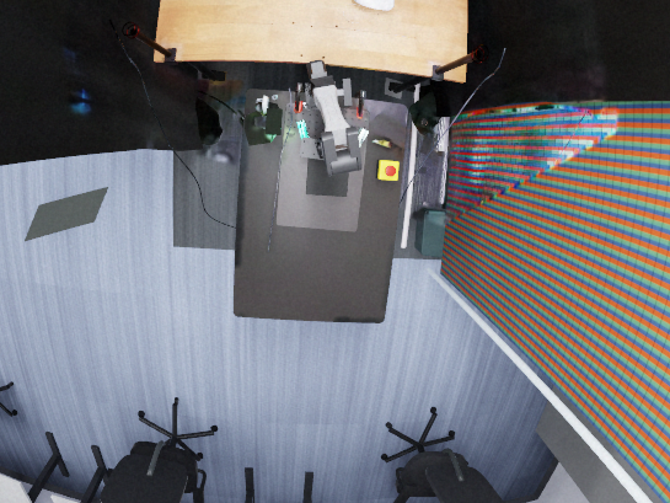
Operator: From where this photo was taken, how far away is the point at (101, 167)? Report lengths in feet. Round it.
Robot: About 7 ft.
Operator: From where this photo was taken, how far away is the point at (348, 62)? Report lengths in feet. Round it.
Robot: About 4 ft.
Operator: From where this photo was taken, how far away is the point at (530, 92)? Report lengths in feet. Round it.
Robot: About 4 ft.
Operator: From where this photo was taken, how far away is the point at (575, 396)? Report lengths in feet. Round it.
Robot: About 3 ft.
